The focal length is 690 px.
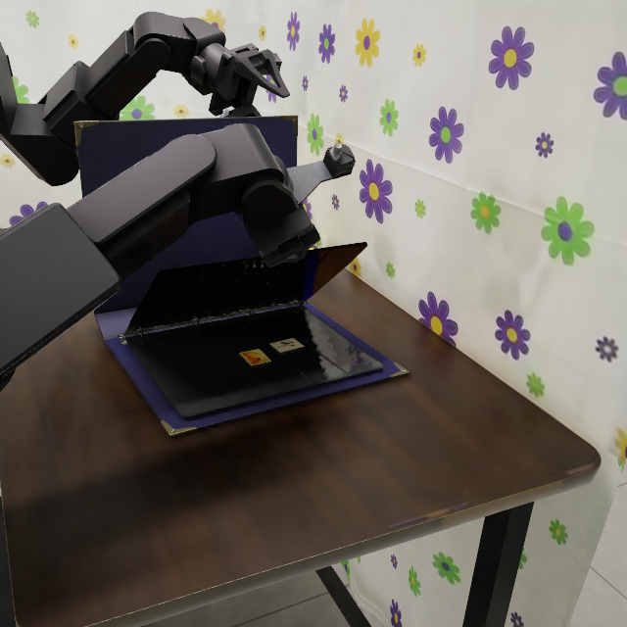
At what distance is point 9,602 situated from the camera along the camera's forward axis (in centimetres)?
113.1

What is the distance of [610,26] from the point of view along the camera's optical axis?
26.02 inches

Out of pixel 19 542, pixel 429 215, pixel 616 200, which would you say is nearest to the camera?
pixel 19 542

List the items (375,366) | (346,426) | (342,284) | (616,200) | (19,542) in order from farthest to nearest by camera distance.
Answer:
(342,284), (375,366), (346,426), (616,200), (19,542)

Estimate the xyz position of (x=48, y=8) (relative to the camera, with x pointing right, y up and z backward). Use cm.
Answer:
(-47.0, 54.1, -121.6)

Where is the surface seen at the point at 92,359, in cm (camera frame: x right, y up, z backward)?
(-28.5, -5.9, -88.5)

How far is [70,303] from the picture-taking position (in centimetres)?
51.9

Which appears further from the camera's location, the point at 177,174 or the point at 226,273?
the point at 226,273

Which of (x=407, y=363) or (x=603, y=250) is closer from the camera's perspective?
(x=603, y=250)

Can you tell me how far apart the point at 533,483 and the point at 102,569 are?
424 millimetres

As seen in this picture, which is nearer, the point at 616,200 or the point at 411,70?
the point at 616,200

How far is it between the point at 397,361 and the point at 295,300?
187 mm

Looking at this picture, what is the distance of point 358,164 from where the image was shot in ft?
3.672

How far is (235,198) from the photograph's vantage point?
66.1 centimetres

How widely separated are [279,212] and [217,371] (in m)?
0.250

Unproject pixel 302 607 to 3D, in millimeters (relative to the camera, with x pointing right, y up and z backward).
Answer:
(-24, -628, -1463)

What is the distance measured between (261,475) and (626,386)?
0.398 meters

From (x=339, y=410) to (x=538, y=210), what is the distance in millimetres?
326

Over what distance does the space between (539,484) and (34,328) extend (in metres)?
0.506

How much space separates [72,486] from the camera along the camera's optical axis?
65.7 cm

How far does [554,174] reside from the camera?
2.477 ft

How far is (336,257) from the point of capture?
0.881 m

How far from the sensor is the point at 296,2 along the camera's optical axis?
123.9 centimetres
